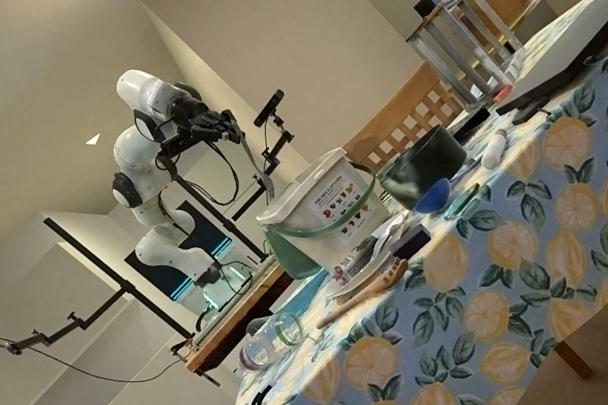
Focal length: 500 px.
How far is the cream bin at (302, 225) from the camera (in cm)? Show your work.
Real size ~ 33.1 cm
Opposite edges: (278, 262), (371, 169)
Apparent size = sqrt((371 - 278)**2 + (262 - 169)**2) = 132 px
Distance = focal length * real size / apparent size = 500 * 33.1 / 132 = 125.4 cm
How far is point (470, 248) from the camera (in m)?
0.763
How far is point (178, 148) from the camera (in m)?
1.247
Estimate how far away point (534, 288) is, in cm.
78.1
